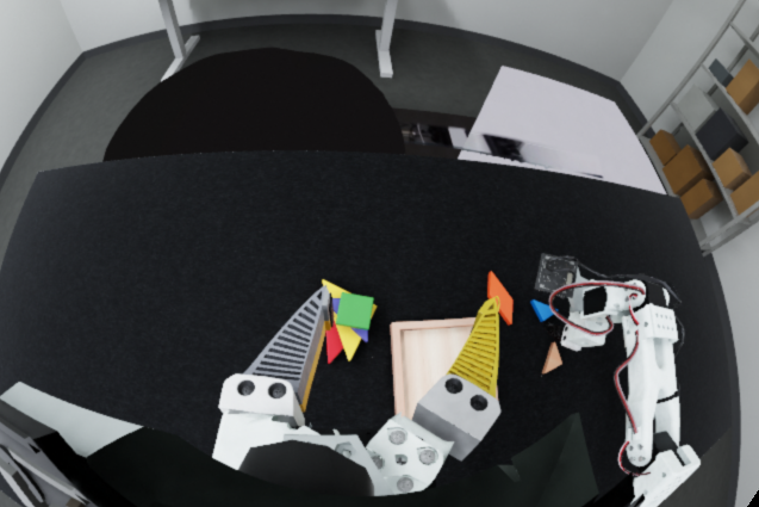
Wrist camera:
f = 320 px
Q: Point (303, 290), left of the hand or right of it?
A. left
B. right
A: A.
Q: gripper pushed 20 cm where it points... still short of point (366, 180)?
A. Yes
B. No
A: A.
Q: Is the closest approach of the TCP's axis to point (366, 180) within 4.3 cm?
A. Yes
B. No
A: B.
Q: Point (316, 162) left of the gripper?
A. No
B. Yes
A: B.
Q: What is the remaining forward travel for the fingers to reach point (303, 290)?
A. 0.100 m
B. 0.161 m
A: B.
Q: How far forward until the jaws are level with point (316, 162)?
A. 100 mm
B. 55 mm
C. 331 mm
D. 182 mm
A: C.
